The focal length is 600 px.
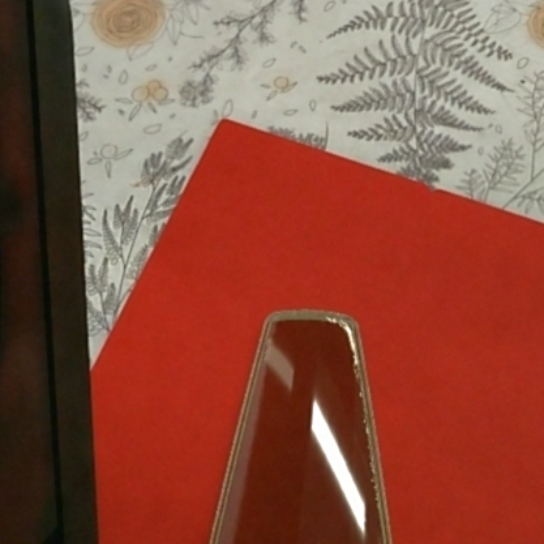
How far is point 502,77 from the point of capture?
31.5cm

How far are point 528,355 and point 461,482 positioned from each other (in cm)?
6.3

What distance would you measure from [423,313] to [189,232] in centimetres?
11.3

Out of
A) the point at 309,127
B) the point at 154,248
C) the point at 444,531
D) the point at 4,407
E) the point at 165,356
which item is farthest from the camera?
the point at 309,127

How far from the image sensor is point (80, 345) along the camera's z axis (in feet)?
0.070

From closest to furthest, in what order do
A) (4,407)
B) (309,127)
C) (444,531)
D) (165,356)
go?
1. (4,407)
2. (444,531)
3. (165,356)
4. (309,127)

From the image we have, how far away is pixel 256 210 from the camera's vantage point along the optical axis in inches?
11.23

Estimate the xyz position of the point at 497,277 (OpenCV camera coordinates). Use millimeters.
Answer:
(103, 2, 268)

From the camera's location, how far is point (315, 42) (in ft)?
1.075

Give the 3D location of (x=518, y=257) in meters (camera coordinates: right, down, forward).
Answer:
(0.114, -0.007, 0.272)

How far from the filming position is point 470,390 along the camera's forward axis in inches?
9.77

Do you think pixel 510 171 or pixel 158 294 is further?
pixel 510 171

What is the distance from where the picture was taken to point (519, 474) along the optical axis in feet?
0.768

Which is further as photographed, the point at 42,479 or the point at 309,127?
the point at 309,127

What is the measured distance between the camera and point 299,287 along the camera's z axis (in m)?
0.269

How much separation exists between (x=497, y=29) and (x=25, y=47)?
0.360 metres

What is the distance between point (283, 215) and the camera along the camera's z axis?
0.284 metres

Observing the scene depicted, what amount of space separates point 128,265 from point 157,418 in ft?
0.237

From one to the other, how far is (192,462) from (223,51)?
212mm

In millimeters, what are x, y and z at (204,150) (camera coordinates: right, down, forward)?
(-33, -59, 299)

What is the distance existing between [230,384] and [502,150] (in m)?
0.177

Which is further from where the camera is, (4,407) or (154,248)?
(154,248)

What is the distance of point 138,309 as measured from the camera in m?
0.267
